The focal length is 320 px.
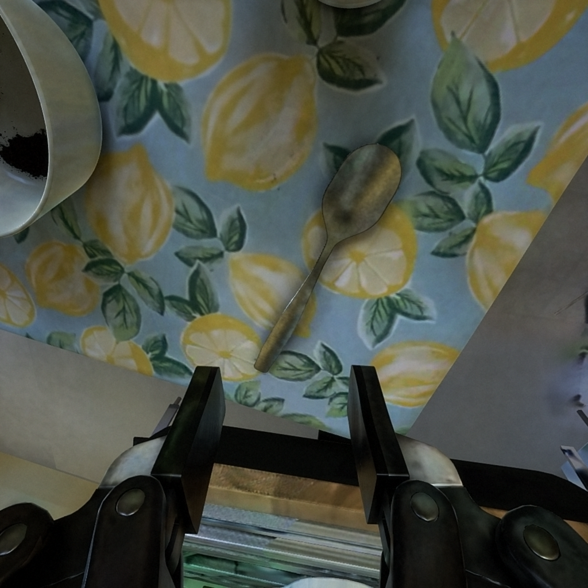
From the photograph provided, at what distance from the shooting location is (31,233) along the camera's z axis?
0.26 meters

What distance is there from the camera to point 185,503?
7.2 centimetres

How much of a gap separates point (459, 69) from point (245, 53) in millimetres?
117

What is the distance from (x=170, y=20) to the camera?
0.18m

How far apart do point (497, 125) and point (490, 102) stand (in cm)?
1.3

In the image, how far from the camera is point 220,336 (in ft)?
0.92

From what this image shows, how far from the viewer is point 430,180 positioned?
194mm

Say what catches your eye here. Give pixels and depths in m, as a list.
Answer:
- metal spoon (360, 181): 0.193 m

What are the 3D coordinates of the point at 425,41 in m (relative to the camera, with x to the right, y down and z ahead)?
(0.068, -0.130, 0.165)

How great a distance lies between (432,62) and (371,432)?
18.8cm

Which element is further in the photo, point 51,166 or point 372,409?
point 51,166

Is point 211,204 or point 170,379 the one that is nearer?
point 211,204

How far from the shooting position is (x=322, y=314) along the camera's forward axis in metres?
0.25

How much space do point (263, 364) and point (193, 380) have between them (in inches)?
7.53

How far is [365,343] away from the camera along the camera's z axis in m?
0.26

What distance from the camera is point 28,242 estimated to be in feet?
0.88

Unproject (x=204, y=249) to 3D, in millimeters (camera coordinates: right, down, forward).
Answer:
(-68, -34, 243)

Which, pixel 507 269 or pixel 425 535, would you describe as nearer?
pixel 425 535
